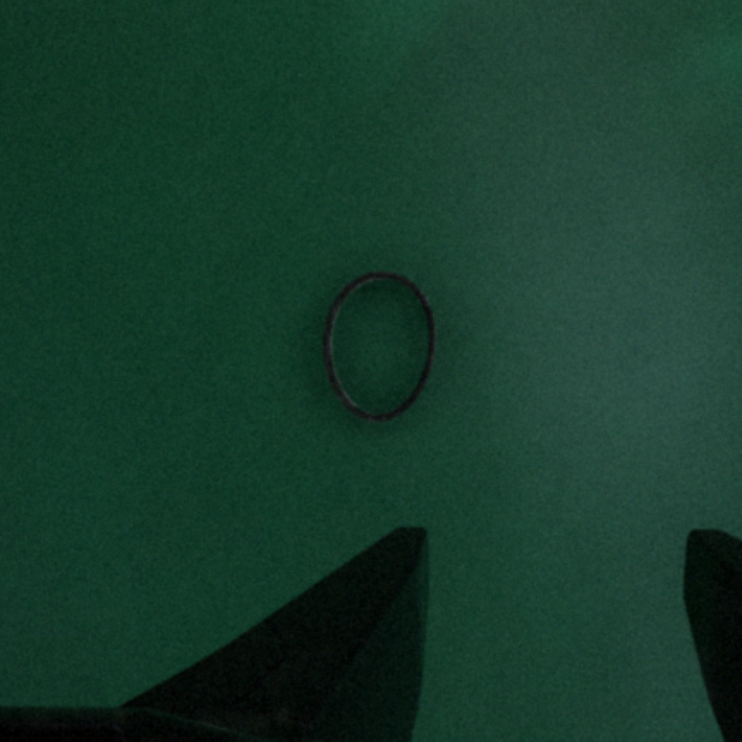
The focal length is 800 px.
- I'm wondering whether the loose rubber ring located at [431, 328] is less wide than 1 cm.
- no
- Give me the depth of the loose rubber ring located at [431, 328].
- 15.7 cm
